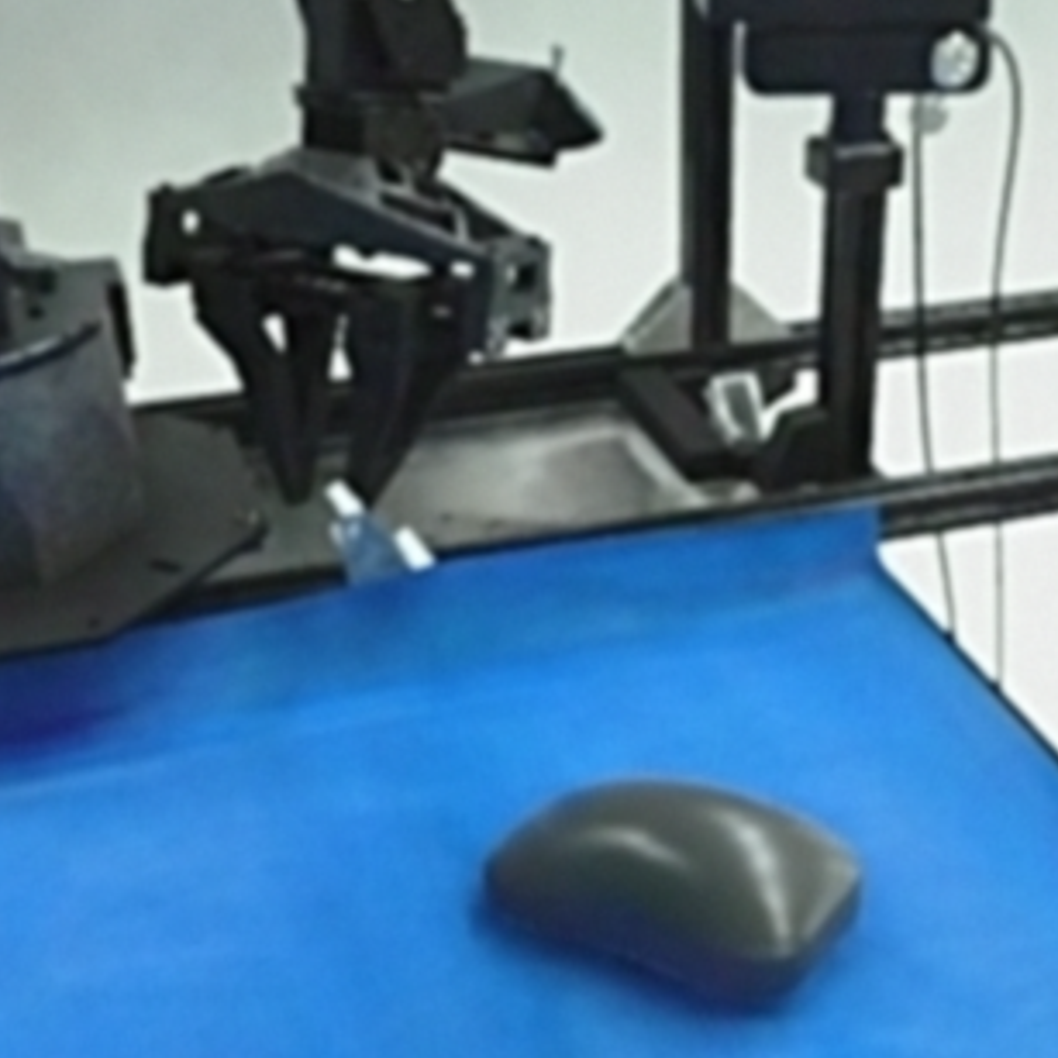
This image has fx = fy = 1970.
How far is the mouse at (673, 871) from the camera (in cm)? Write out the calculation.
Physical size ≈ 10.1 cm
Edges: (524, 818), (844, 933)
Size in pixels = √((844 - 524)² + (933 - 818)²) = 340 px
Distance from the camera = focal length × physical size / size in pixels = 1970 × 10.1 / 340 = 58.5 cm
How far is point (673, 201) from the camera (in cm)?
112.3
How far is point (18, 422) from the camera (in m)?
0.613
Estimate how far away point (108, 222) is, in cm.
101.4
